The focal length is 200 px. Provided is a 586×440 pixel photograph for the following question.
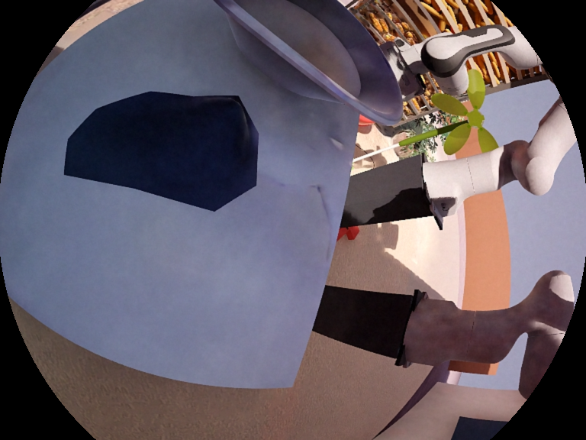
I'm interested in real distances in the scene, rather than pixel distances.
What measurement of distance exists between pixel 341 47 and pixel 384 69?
100 millimetres

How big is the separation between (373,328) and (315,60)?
0.524m

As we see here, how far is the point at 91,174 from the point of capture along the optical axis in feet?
0.370

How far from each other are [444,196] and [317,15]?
0.549 metres

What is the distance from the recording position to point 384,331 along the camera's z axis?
0.363m

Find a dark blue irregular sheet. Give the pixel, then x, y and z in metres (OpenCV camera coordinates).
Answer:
[200, 172], at (-0.086, -0.044, 0.173)

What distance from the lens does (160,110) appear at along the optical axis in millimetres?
150

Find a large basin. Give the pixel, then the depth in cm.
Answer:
(352, 60), 32.1 cm

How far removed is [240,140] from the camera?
7.46 inches

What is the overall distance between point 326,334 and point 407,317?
218mm

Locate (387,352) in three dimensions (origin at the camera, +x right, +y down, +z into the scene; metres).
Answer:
(0.196, 0.275, 0.329)

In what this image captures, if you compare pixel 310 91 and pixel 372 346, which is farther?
pixel 372 346

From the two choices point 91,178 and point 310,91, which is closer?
point 91,178

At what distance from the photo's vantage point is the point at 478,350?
20.1 cm

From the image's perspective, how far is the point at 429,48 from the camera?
0.804 feet

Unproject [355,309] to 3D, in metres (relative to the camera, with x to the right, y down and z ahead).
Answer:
(0.154, 0.220, 0.449)

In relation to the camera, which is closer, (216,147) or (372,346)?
(216,147)

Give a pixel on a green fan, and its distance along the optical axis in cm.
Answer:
(460, 133), 55.8 cm

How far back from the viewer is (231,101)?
16.9 centimetres

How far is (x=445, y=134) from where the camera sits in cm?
131.0
